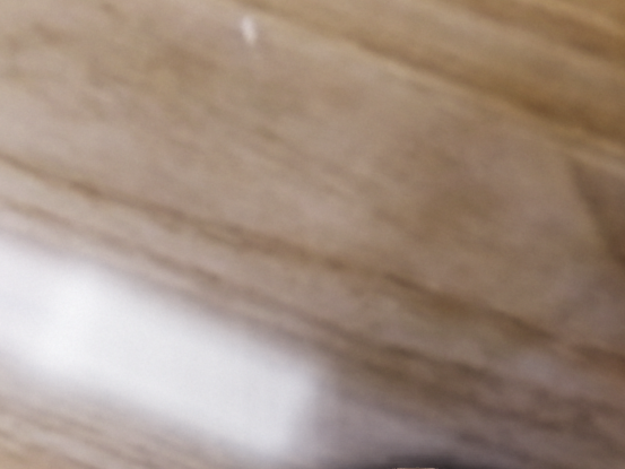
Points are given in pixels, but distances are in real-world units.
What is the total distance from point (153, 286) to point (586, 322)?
0.073 metres

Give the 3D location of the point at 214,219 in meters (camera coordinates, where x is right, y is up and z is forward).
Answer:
(-0.016, 0.002, 0.169)

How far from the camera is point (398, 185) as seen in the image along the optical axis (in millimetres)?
165

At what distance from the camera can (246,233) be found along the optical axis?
6.63 inches

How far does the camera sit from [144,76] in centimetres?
16.9

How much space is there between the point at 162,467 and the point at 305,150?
0.060 metres

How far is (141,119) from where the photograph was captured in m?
0.170

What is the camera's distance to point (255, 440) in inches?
6.68

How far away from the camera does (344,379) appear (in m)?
0.168

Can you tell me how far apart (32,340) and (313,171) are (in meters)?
0.056

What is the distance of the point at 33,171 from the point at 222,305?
0.039 meters

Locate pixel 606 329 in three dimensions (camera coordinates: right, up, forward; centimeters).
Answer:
(4.9, -1.6, 16.3)

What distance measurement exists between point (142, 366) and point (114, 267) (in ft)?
0.058

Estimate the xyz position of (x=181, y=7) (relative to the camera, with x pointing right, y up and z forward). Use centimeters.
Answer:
(-2.1, 3.7, 16.8)

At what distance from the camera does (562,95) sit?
0.162 metres

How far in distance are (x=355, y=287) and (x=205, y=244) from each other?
0.086ft

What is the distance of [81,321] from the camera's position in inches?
6.77

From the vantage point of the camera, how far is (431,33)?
164mm
